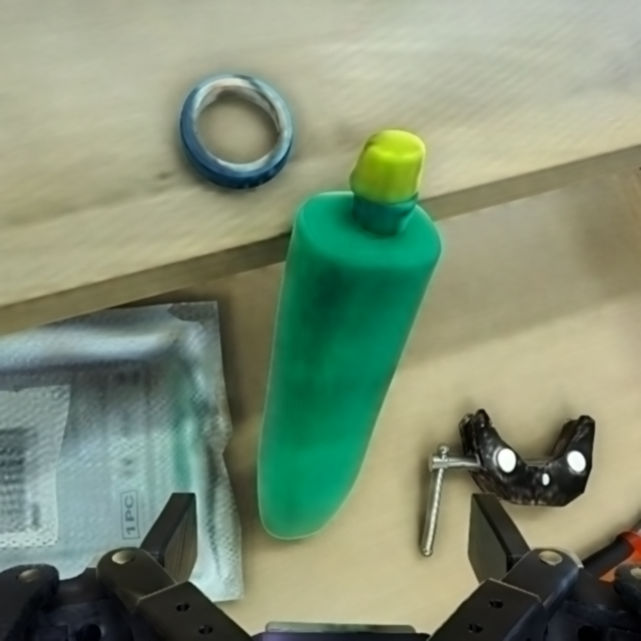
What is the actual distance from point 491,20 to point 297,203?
106mm

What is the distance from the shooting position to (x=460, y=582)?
1.127ft

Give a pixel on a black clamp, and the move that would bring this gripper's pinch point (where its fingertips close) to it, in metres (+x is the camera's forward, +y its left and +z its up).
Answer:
[563, 483], offset (0.139, -0.126, -0.028)

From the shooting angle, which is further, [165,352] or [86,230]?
[165,352]

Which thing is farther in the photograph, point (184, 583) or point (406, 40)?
point (406, 40)

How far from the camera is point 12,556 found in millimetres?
299

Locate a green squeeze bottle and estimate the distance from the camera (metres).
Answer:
(328, 370), 0.218 metres

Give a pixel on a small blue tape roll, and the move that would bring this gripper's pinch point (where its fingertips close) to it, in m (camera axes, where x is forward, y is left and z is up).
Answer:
[208, 91], offset (0.003, 0.040, 0.133)

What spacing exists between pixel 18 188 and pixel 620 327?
34.3 cm

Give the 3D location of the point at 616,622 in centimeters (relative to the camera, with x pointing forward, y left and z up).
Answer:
(13.5, -6.3, -6.4)

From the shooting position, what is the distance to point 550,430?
0.370m

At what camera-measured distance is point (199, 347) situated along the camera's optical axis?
13.16 inches

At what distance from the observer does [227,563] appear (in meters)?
0.316

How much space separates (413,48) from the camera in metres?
0.229

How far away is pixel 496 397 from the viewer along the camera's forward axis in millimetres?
369

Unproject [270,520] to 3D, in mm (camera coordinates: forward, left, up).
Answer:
(303, 24, -95)

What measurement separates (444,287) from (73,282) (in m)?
0.237

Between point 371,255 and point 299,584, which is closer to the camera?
point 371,255

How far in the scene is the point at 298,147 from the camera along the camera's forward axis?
21.4 cm

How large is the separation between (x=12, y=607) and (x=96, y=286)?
9.9cm
